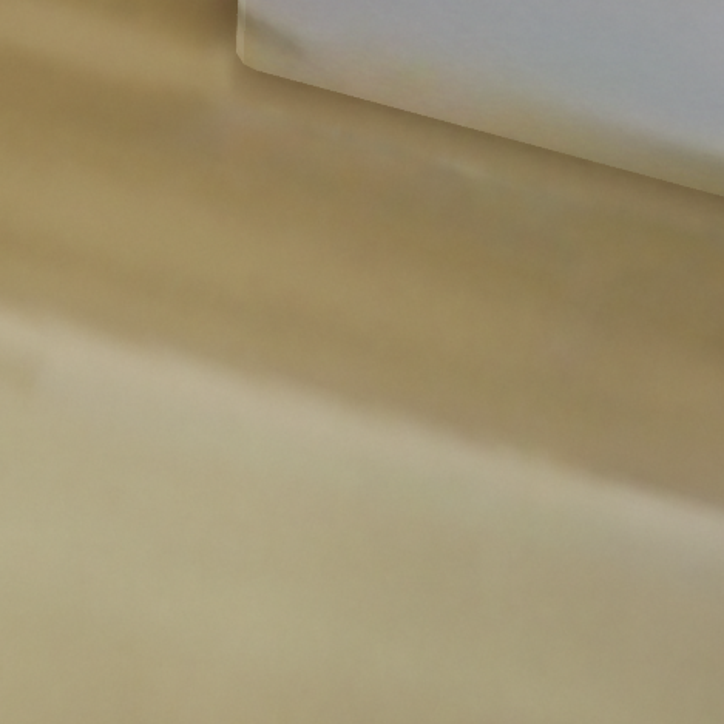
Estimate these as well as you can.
Need depth of point column 514, row 128 from the camera. (Unit: cm) Roughly is fine.
Its depth is about 19cm.

If you measured straight from point column 514, row 128 to point column 326, row 53 with a ruler, what would you get? (Unit: cm) Roughly is fine.
3cm or so.

Please estimate how far point column 409, row 34 lies from point column 684, row 128. (Unit: cm) Roughly is fine.
approx 4cm

